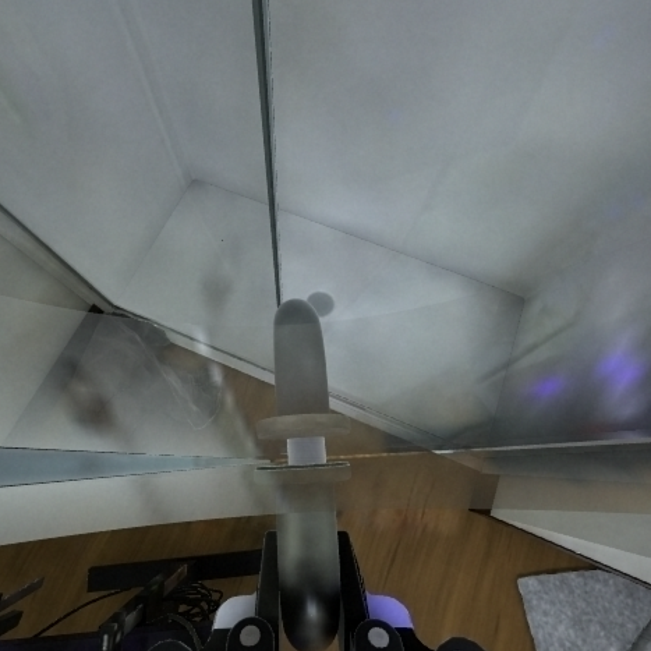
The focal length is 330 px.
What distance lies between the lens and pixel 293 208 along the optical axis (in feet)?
5.02

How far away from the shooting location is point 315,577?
0.279ft

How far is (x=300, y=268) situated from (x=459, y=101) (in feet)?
2.41

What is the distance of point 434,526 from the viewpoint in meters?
1.11

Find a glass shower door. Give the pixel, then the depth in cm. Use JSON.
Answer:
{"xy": [612, 336], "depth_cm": 2.5}

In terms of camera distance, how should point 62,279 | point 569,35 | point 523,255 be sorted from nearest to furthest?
point 569,35 → point 62,279 → point 523,255

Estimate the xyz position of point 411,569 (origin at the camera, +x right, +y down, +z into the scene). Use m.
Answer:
(0.277, 0.827, 1.048)

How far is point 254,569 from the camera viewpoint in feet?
3.04

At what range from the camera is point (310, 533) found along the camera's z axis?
89 millimetres

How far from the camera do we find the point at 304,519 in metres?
0.09

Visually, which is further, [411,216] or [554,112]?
[411,216]

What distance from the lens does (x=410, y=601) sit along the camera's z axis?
1009 millimetres

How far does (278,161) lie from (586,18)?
2.870 ft

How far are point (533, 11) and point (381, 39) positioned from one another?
1.013 feet

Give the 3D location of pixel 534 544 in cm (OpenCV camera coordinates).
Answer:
(69.8, 76.3, 112.9)

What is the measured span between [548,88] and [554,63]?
49 mm

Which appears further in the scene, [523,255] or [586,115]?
[523,255]

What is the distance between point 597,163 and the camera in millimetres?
1003
